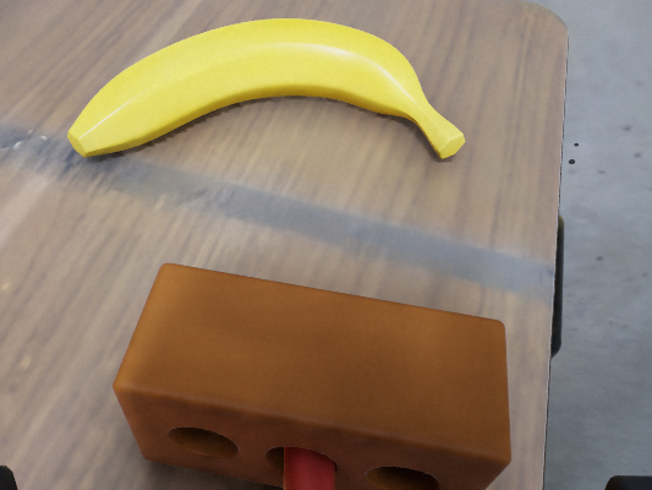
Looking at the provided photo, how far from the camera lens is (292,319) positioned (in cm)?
16.3

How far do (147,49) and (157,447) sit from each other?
0.226 metres

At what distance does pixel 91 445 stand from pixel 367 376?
9.7 centimetres

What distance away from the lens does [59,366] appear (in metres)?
0.205

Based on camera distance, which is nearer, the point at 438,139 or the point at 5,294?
the point at 5,294

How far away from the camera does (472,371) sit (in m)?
0.158

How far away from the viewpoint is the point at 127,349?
6.06 inches

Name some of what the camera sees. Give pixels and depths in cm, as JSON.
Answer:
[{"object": "orange brick block", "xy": [404, 374], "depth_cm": 15.6}, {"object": "yellow banana", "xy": [372, 72], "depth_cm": 28.2}]

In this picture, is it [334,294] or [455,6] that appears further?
[455,6]

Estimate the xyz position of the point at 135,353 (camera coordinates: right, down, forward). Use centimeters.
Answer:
(-4.9, 2.8, 15.2)

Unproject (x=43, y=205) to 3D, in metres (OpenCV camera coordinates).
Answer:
(-0.119, -0.017, 0.249)

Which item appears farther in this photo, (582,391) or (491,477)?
(582,391)

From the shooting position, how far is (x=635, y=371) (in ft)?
2.053

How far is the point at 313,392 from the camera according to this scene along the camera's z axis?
0.150 m

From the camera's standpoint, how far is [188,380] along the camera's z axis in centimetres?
14.9

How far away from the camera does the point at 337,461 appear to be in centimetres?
16.1

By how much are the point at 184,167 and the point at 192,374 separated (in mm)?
140

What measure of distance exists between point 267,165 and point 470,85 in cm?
12.6
